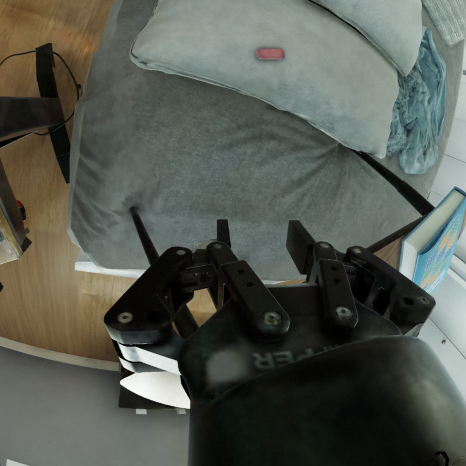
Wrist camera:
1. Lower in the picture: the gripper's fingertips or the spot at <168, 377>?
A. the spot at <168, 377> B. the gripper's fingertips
A
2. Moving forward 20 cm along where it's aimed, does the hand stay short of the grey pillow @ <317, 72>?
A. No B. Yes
B
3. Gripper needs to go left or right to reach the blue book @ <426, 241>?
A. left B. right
B
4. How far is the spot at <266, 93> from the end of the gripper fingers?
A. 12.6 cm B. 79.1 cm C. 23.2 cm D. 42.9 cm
D
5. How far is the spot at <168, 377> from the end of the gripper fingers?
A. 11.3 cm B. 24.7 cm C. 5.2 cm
B
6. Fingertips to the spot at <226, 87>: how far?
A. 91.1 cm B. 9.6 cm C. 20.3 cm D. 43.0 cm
D
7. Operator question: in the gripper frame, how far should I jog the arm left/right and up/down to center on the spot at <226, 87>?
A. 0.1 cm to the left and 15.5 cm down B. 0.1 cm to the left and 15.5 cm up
B
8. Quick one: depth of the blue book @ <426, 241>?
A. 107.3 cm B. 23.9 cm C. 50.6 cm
B
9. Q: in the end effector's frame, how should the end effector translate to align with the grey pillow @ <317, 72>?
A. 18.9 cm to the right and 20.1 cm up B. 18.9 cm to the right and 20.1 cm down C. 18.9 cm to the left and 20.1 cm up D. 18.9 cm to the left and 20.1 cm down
A
